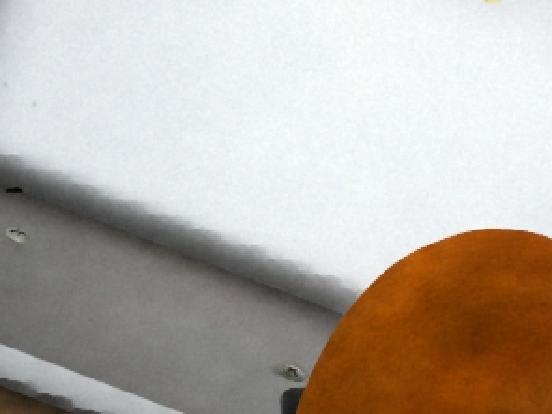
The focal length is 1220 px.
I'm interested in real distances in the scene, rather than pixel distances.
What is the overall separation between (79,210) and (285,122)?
0.078 m

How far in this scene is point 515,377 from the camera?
0.435 ft

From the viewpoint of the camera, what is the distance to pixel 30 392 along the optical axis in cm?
33.3

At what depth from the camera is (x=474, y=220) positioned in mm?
405

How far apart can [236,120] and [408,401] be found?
0.885 ft

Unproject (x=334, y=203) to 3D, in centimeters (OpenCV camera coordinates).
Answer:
(1.9, -0.1, 40.7)

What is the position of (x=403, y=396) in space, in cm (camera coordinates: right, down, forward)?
(1.4, 2.1, 13.6)

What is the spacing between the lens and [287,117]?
397 mm

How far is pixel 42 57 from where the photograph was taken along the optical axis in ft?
1.299

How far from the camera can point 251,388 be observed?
1.167 ft

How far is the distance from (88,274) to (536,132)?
14.9 centimetres

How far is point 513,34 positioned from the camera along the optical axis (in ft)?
1.254

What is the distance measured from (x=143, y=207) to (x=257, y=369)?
0.078 metres

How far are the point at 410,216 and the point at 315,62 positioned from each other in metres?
0.061

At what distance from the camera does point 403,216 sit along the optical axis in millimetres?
407

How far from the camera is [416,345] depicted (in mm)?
139

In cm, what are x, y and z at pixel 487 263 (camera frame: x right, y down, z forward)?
(2.5, 0.7, 14.9)

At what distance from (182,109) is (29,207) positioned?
6.2 centimetres
